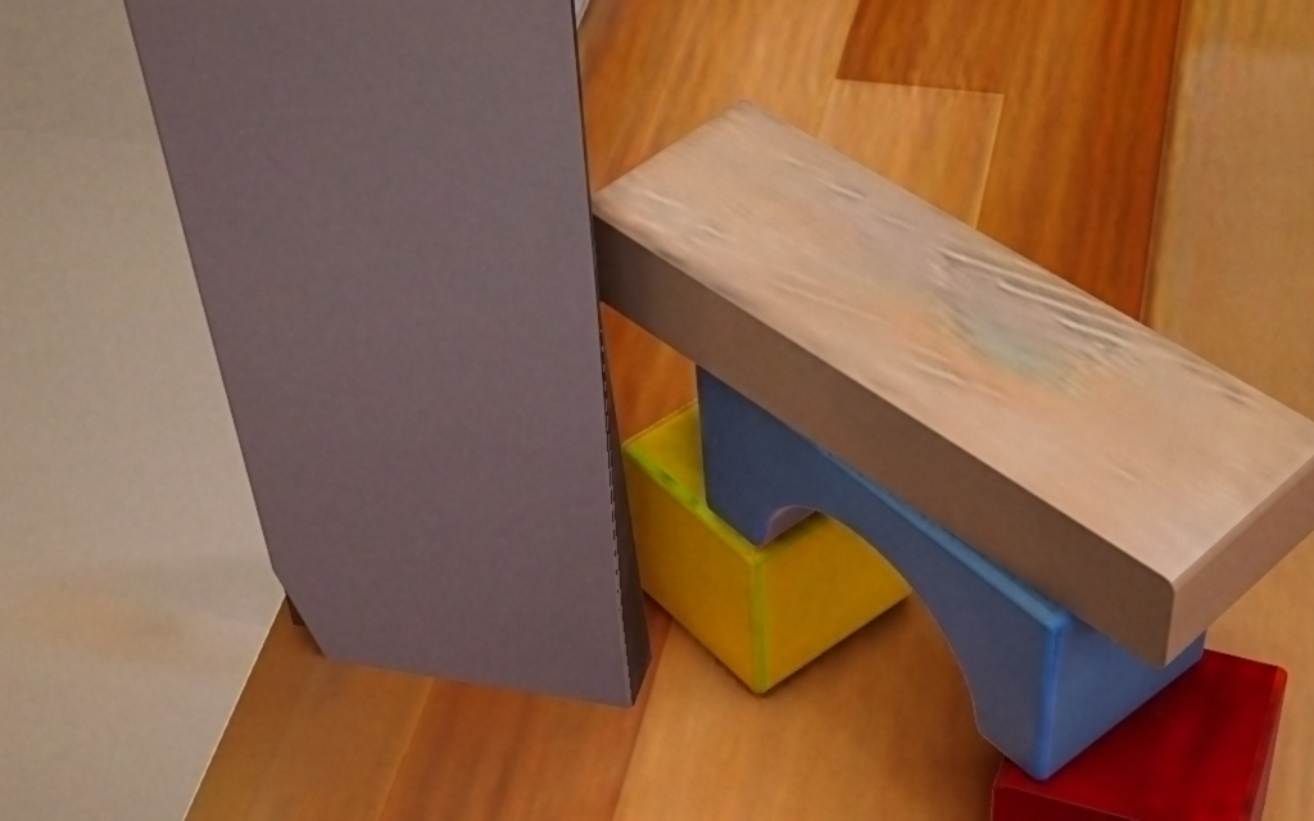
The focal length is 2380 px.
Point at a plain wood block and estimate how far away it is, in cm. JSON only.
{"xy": [855, 321], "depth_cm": 27.0}
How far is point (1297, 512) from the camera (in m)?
0.255
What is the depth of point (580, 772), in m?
0.319
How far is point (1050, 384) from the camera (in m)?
0.261
